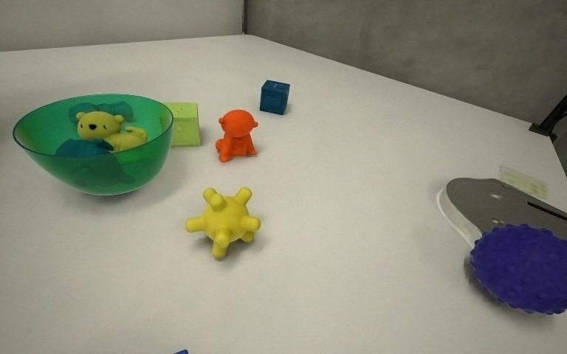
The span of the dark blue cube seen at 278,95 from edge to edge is 61 millimetres.
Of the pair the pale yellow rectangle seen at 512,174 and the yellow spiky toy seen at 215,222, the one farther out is the pale yellow rectangle.
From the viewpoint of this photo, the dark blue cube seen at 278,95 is 528 millimetres away.
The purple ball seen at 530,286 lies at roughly 222 millimetres from the camera.
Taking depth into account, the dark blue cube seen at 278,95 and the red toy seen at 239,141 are 191 millimetres apart.
